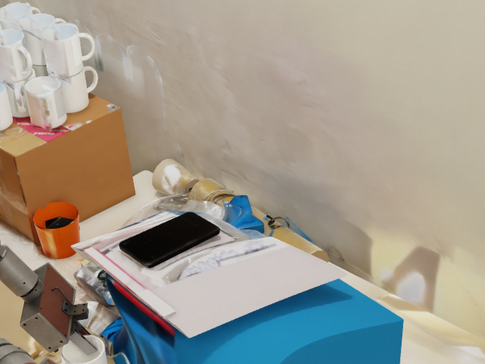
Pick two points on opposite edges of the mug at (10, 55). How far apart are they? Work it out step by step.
True span ≈ 12.1 cm
Edges: (4, 29), (16, 81)
Span in pixels = √((16 − 4)² + (81 − 29)²) = 53 px
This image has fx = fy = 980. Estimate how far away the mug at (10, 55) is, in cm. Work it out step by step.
Depth = focal length × true span / span in pixels = 980 × 12.1 / 53 = 223.7 cm
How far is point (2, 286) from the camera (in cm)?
217.9
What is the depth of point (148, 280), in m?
1.80
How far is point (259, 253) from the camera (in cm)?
186.8
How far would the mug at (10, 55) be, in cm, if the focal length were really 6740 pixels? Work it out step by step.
Depth = focal length × true span / span in pixels = 6740 × 12.1 / 53 = 1538.8 cm
